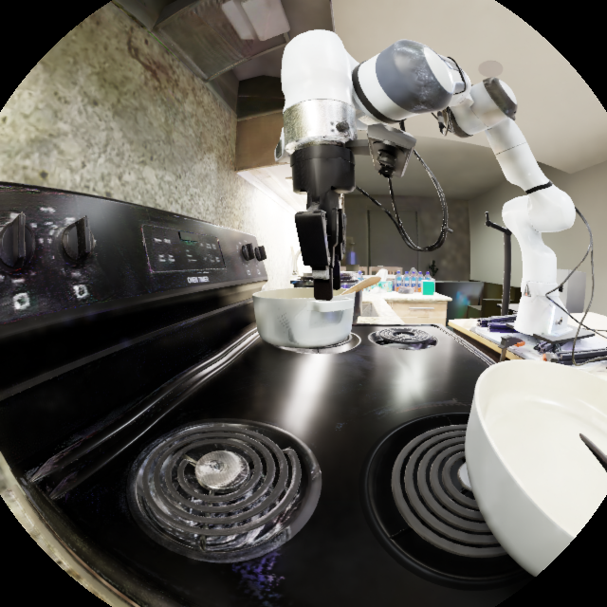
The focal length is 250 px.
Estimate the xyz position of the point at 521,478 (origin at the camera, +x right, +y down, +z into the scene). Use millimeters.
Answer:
(179, 144, 109)

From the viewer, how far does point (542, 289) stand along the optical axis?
42.6 centimetres

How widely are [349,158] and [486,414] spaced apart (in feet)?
1.037

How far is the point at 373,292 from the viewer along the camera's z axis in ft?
6.597

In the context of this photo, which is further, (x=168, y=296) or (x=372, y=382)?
(x=372, y=382)

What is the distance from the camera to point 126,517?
0.338ft

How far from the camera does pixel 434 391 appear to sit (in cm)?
31.1

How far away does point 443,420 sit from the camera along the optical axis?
0.814 ft

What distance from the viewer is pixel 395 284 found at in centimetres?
211.1

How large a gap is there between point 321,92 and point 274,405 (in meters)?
0.378

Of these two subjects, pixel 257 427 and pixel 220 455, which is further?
pixel 257 427

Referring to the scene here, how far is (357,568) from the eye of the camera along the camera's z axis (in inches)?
3.41

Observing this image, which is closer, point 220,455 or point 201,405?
point 220,455

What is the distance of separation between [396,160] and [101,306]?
357mm

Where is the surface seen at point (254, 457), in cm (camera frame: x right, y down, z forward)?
(-4.5, 14.3, 19.6)

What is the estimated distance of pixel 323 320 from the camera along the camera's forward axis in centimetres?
49.0

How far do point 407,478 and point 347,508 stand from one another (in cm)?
5.8
